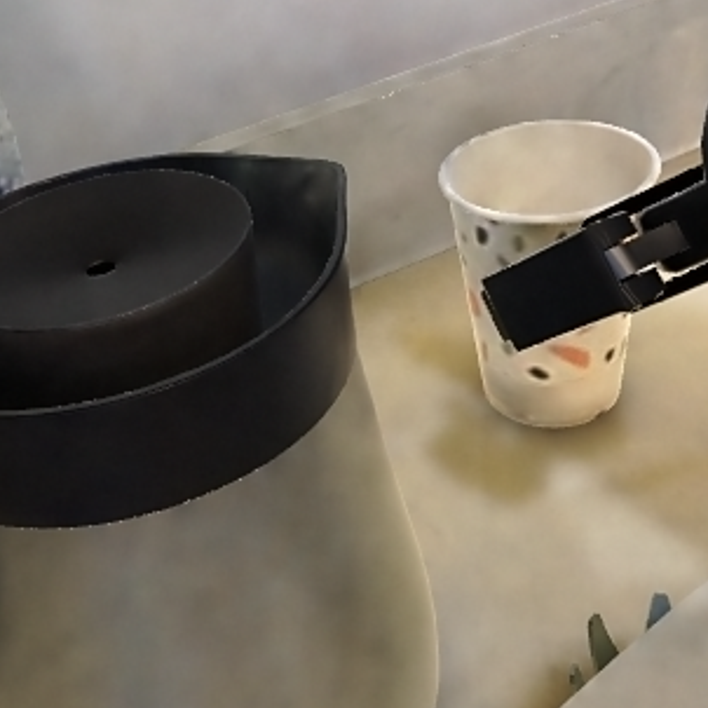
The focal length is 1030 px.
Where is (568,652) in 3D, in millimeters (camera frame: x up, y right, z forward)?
(-98, 70, 369)

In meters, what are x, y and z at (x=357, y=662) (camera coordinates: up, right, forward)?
(-0.081, 0.000, 0.285)

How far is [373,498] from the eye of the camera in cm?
28.6

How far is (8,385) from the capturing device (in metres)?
0.245

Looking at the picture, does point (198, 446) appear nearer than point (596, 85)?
Yes

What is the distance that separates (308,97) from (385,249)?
9.6cm

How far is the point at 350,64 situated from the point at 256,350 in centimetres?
35.4

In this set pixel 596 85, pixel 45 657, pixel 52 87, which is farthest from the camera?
pixel 596 85

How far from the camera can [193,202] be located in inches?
11.04

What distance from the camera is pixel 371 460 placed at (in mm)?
286

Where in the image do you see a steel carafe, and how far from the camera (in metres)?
(174, 545), 0.241 metres

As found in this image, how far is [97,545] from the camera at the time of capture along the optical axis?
0.237 m

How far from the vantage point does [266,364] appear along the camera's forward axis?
9.07 inches

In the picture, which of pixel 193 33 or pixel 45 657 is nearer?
pixel 45 657

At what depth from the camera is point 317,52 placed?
1.739 ft

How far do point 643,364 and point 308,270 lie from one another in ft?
0.788

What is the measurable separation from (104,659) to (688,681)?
16.1 centimetres

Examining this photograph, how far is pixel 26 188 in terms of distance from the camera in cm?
31.2
